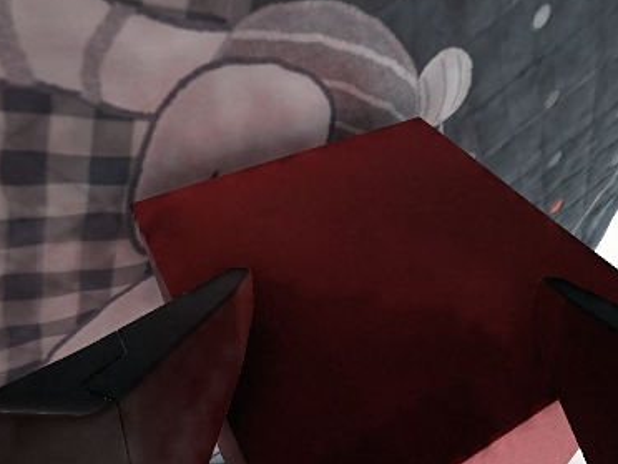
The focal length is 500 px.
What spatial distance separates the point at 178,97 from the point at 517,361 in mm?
109

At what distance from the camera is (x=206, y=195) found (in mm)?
143

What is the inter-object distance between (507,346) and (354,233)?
47 millimetres

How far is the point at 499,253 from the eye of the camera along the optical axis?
0.405 feet

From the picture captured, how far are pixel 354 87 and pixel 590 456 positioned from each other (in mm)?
123

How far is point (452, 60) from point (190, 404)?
0.150 meters

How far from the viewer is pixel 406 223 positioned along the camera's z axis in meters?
0.132

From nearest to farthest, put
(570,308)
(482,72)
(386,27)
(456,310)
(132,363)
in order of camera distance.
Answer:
1. (132,363)
2. (570,308)
3. (456,310)
4. (386,27)
5. (482,72)

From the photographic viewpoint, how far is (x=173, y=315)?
8.0cm

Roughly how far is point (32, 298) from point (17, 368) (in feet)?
0.108

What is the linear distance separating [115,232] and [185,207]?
3.3 cm

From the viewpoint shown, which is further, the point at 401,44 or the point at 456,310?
the point at 401,44

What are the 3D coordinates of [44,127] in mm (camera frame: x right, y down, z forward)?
(-65, -26, 131)

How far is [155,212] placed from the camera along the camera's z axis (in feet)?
0.454

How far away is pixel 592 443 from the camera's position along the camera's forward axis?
0.080 meters

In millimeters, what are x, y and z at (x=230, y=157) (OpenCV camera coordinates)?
(-24, -23, 159)

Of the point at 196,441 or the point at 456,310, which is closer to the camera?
the point at 196,441

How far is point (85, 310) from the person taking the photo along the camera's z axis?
175 mm

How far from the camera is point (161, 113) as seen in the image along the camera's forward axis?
14.2 cm

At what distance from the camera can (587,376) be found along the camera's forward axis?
0.267ft

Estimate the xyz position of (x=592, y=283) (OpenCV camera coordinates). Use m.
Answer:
(0.069, 0.012, 0.115)

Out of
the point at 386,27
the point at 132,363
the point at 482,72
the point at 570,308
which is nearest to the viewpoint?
the point at 132,363

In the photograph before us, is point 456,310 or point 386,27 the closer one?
point 456,310
